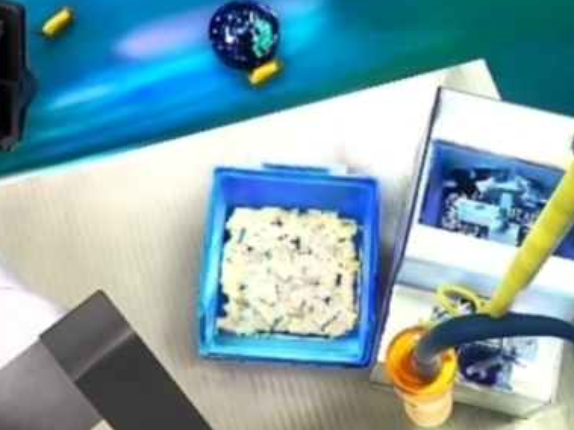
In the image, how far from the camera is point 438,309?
646mm

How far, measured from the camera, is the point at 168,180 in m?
0.76

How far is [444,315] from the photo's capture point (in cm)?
64.5

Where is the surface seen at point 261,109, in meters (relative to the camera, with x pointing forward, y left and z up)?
(0.781, 0.020, 0.083)

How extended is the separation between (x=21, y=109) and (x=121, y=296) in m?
0.15

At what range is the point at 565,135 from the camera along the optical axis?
2.047 ft

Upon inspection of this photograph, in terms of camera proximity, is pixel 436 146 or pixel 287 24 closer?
pixel 436 146

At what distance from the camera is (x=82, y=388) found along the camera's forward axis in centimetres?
33.0

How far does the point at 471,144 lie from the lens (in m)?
0.62

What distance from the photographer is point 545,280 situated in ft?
1.94

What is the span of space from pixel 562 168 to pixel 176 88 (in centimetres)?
32.0

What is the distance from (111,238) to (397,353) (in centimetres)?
31.8

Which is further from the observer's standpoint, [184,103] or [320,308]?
[184,103]

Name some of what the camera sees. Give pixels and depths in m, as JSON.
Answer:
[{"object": "dark cable", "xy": [474, 327], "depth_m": 0.384}, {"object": "blue bin", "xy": [250, 182], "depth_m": 0.705}]

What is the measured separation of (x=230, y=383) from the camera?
703 mm

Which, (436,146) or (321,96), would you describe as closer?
(436,146)

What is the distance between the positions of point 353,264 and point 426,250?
134 mm

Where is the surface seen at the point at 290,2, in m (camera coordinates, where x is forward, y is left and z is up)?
(0.814, -0.003, 0.175)
